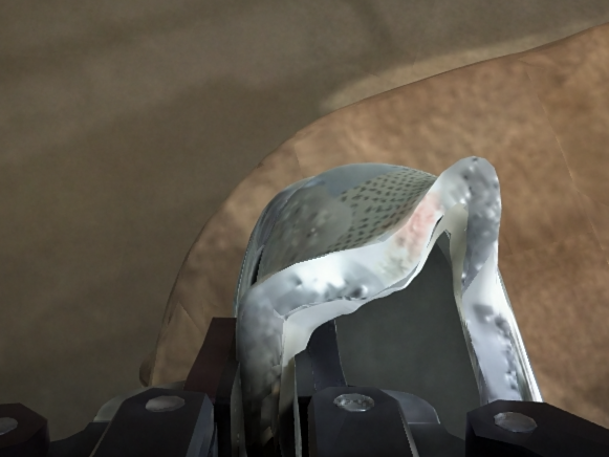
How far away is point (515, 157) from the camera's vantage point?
0.939 ft

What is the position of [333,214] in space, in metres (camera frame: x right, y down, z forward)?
(0.005, -0.003, 0.143)

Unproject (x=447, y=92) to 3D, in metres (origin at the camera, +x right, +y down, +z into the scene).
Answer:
(0.055, -0.052, 0.294)

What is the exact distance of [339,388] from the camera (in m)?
0.10

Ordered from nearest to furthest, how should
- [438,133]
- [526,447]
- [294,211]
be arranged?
[526,447]
[294,211]
[438,133]

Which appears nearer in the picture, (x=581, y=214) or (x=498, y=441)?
(x=498, y=441)

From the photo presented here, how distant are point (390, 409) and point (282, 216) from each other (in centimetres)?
7.3

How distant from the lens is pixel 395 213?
13.1cm

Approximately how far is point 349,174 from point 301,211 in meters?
0.01

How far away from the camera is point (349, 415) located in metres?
0.09

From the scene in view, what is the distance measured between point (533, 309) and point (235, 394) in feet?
0.59

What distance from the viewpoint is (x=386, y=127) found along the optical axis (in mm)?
288

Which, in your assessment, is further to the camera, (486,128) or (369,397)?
(486,128)

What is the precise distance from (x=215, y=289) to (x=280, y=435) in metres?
0.14

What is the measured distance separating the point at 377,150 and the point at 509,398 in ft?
0.59

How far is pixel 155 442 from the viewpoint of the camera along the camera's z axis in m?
0.09

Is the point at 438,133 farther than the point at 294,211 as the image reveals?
Yes

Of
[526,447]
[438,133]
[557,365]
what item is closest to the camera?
[526,447]

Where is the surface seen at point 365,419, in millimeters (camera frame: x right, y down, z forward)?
(7, 23, 92)

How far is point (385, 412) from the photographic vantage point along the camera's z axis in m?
0.09

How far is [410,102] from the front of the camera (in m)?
0.29

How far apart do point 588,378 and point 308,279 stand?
18.1 cm

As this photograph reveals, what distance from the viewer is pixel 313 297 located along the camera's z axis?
4.51 inches
